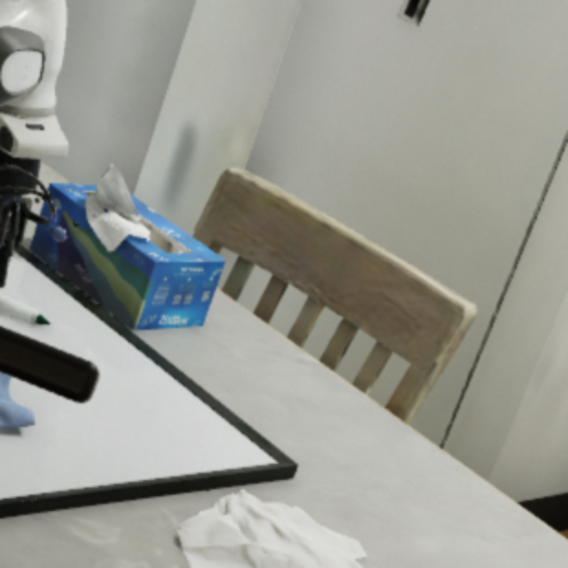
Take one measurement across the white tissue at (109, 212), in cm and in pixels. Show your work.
Actual size ≈ 6.0 cm
Edges: (89, 223), (132, 201)
Size in pixels = √((132 - 89)² + (223 - 201)²) = 48 px
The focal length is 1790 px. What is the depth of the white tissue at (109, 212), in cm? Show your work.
Distance = focal length × actual size / size in pixels = 1790 × 6.0 / 48 = 223.8 cm
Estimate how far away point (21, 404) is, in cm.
184.7
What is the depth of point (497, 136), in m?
3.537
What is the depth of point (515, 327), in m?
3.504
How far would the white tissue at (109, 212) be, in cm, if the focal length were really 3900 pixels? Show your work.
Distance = focal length × actual size / size in pixels = 3900 × 6.0 / 48 = 487.5 cm
